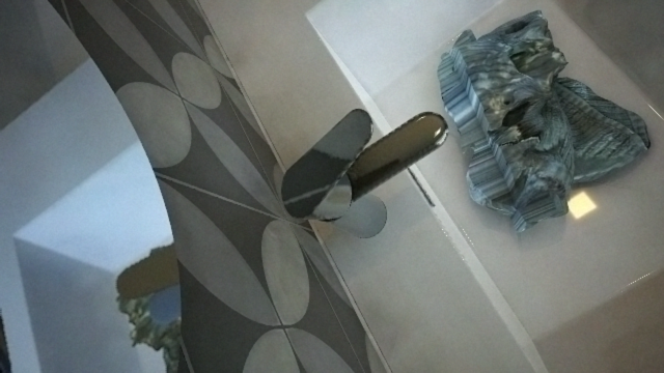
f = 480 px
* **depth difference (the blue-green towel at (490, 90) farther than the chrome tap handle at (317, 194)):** 16.0 centimetres.
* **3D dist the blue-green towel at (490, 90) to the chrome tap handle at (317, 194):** 27.2 centimetres.
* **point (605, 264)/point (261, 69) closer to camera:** Point (605, 264).
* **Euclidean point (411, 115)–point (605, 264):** 30.1 centimetres.
